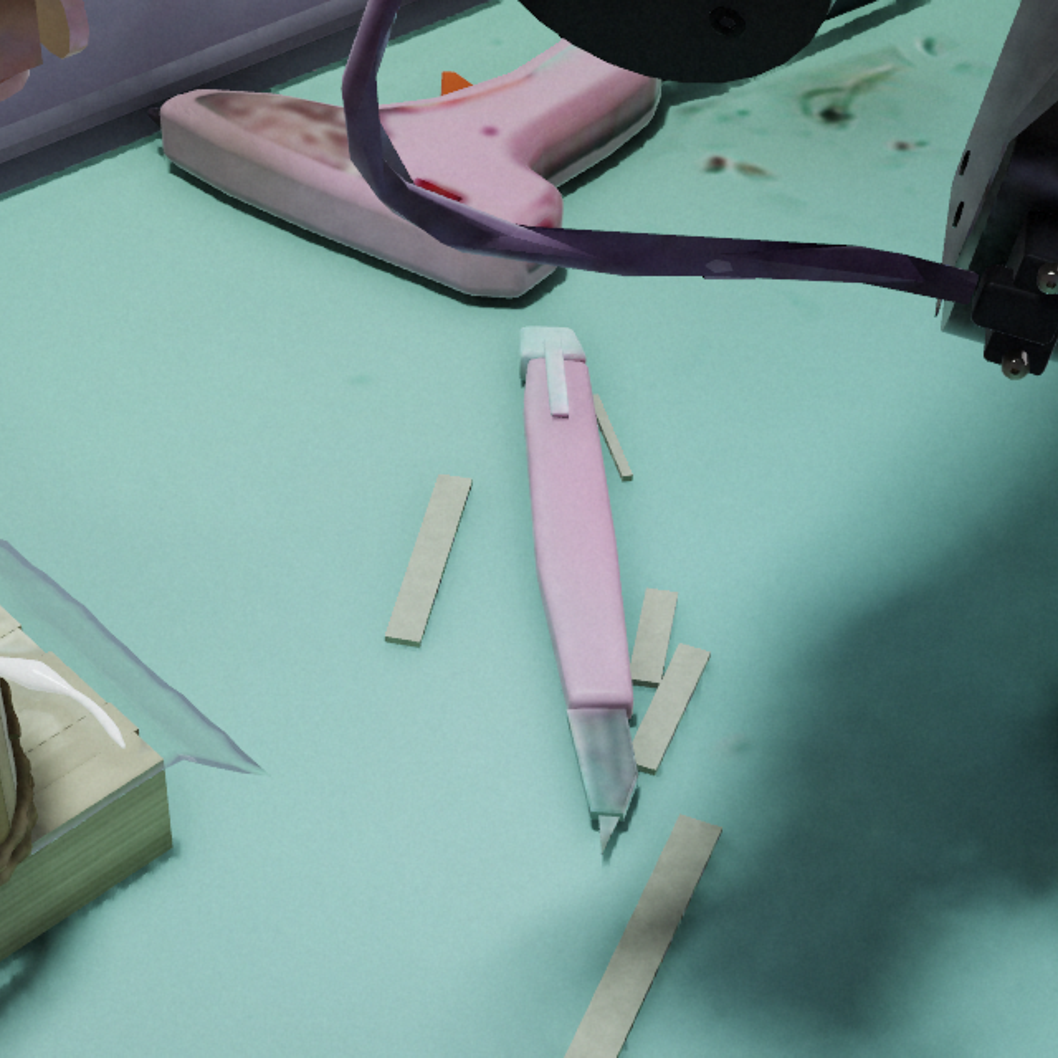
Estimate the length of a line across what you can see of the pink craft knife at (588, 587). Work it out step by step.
Real span ~ 1.9 cm
Opposite edges: (540, 592), (621, 584)
Apparent span = sqrt((621 - 540)**2 + (592 - 584)**2) = 81 px
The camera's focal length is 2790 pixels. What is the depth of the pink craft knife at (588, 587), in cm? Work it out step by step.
Distance from the camera = focal length * real span / apparent span = 2790 * 1.9 / 81 = 65.4 cm
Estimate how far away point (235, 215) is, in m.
0.771
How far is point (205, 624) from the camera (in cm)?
66.0
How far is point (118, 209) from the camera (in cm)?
77.6
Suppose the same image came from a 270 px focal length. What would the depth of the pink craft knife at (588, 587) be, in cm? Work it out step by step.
Distance from the camera = focal length * real span / apparent span = 270 * 1.9 / 81 = 6.3 cm
